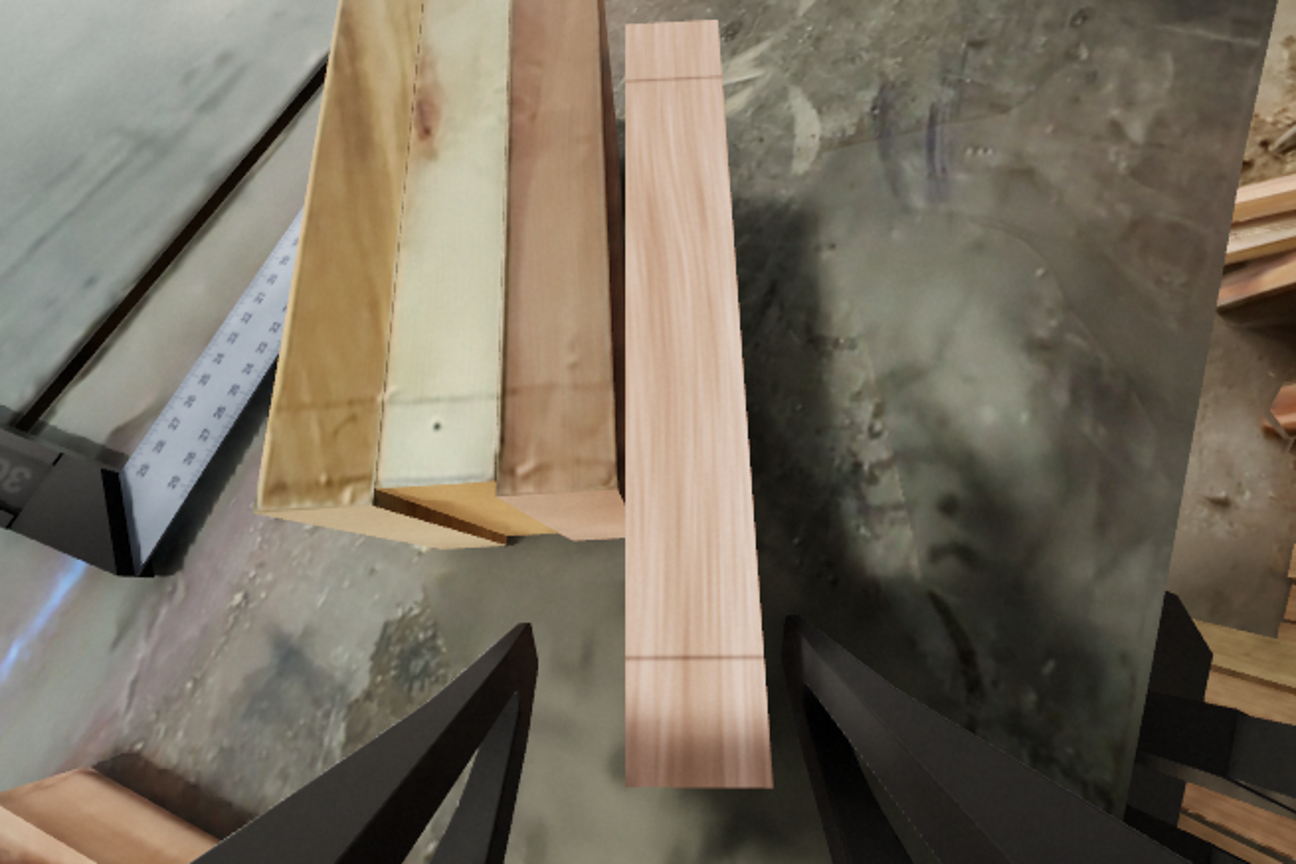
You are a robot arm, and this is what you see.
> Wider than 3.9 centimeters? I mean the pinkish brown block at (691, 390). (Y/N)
N
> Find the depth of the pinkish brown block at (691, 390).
Approximately 92 millimeters.
